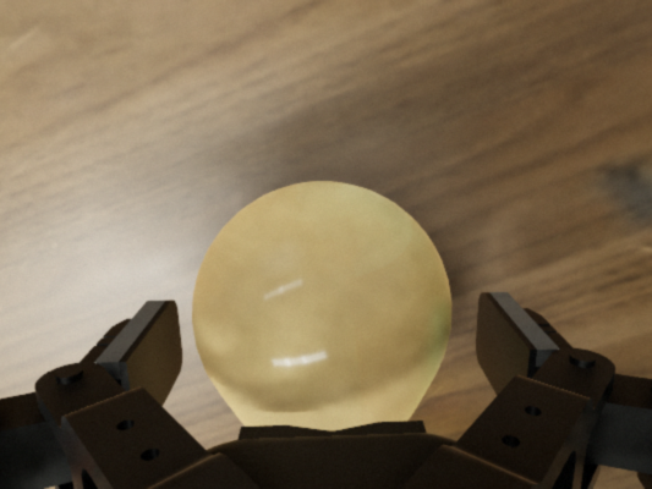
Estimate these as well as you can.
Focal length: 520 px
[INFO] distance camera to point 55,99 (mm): 163
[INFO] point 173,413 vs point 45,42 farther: point 173,413
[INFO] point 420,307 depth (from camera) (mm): 116
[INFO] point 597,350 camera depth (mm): 184
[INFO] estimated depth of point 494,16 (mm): 153
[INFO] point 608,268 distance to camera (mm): 174
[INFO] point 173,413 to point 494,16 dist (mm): 175
